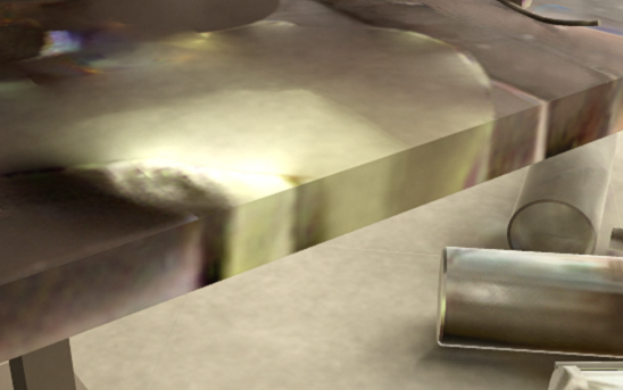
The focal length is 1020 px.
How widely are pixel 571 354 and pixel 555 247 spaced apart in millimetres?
278

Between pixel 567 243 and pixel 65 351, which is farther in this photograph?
pixel 567 243

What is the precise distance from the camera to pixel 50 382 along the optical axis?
0.726m

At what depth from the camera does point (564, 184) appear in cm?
149.0

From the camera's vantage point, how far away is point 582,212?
56.95 inches

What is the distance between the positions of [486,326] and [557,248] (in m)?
0.328

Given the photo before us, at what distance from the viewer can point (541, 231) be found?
1.602 meters

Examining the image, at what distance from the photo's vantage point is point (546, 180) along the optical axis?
151.0cm

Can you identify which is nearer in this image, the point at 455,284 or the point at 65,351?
the point at 65,351

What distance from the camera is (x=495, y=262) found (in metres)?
1.309

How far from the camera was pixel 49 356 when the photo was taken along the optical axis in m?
0.716

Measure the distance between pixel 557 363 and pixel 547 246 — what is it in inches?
20.34

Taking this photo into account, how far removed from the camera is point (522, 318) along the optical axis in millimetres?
1284

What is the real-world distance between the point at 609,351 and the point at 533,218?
1.165ft

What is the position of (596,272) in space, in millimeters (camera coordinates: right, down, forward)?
(362, 98, 1293)

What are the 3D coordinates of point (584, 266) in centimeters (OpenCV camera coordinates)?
(35.0, 9.2, 130.1)

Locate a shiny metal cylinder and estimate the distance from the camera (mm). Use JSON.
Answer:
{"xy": [571, 290], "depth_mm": 1281}

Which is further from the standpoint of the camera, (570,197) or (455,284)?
(570,197)
